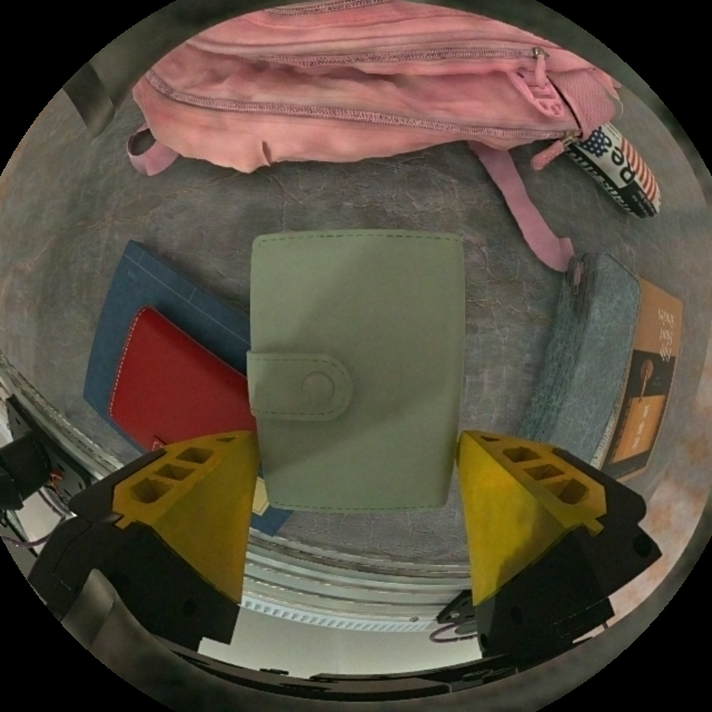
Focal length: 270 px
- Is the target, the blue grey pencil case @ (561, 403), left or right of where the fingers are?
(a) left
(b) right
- b
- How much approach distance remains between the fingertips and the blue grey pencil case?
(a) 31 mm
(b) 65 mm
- a
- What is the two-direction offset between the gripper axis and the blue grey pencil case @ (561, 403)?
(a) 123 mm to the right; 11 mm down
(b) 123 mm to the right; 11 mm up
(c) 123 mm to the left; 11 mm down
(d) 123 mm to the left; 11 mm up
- a
